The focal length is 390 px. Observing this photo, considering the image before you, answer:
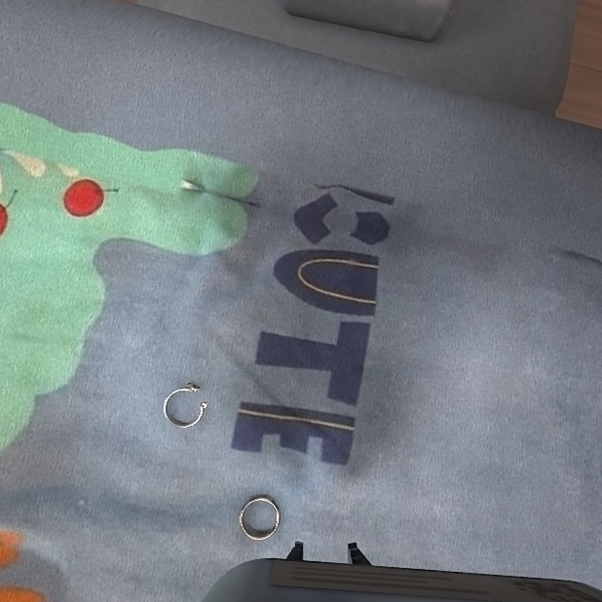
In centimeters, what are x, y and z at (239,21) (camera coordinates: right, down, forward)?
(-7.3, -33.1, 48.5)

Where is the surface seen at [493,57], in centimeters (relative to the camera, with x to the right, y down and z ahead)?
(23.6, -29.6, 48.9)

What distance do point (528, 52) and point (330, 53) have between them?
0.247 metres

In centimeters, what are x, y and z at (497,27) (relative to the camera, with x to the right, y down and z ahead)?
(24.1, -33.3, 49.1)

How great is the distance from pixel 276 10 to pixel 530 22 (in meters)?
0.314

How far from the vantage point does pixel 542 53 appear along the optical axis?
0.496 metres

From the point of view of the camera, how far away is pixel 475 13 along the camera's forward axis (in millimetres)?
492

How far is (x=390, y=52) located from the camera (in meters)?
0.485

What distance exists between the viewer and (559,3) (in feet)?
1.649

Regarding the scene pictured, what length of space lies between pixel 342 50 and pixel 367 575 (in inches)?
21.91

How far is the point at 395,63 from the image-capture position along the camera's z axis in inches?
19.06

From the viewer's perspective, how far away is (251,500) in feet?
0.632

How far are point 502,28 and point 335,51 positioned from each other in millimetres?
208

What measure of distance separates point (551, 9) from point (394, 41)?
20.9 centimetres

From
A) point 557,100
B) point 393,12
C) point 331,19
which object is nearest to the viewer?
point 393,12

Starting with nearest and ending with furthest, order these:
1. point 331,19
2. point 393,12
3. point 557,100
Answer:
1. point 393,12
2. point 331,19
3. point 557,100

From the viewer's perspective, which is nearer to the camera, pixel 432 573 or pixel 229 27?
pixel 432 573

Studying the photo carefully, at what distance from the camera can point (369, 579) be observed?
3.2 centimetres

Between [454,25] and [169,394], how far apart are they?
0.543m

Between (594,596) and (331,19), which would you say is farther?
(331,19)

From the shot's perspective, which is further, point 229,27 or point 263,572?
point 229,27

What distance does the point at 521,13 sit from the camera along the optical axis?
1.621 ft

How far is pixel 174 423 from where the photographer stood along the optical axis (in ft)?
0.639
